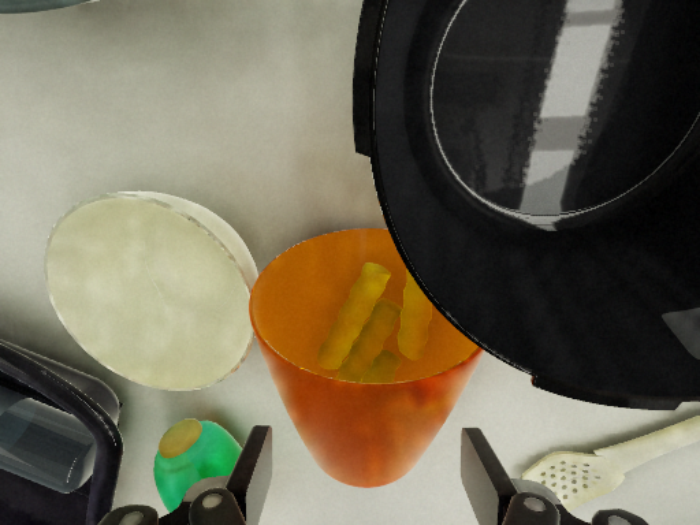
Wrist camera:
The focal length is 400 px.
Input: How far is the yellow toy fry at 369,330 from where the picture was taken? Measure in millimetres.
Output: 168 mm
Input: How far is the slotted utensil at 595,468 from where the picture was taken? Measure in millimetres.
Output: 191 mm
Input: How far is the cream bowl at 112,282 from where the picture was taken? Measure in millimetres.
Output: 175 mm
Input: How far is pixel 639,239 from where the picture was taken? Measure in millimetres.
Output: 134 mm
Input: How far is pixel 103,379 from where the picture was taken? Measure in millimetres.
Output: 221 mm
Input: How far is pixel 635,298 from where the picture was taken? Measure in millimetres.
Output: 112 mm
